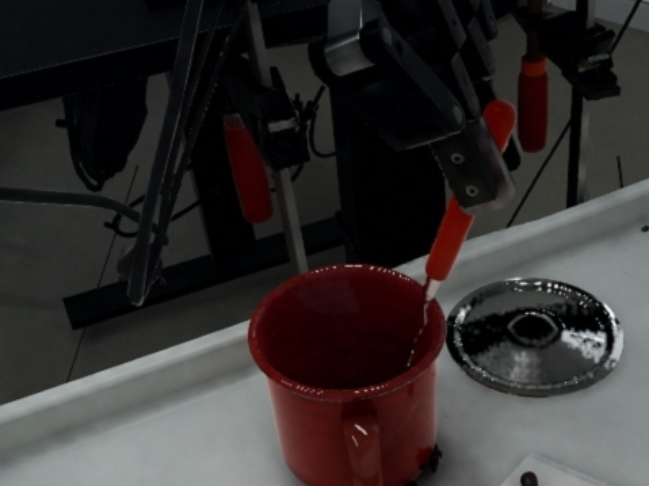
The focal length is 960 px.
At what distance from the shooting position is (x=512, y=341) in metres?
0.534

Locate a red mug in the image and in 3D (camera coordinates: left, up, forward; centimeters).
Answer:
(351, 301), at (-1.4, -3.0, 48.9)

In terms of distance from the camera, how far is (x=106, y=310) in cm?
165.8

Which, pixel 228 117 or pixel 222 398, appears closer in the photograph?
pixel 222 398

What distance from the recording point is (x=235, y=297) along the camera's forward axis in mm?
1754

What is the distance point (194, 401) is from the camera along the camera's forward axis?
1.732 ft

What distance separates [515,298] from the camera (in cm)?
56.8

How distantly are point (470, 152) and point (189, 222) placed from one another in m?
1.651

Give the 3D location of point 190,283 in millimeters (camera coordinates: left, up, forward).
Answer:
(236, -72, 1694)

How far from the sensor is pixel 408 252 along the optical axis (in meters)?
0.736

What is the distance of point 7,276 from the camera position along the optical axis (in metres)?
1.871

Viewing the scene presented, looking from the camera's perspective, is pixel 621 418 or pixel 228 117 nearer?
pixel 621 418

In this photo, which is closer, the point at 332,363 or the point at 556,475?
the point at 556,475

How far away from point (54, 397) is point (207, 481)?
9.5 centimetres

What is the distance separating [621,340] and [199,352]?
9.14 inches

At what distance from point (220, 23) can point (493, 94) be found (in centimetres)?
21.0

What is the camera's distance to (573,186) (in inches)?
25.54

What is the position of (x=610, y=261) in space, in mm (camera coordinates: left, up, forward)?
(-175, -12, 590)
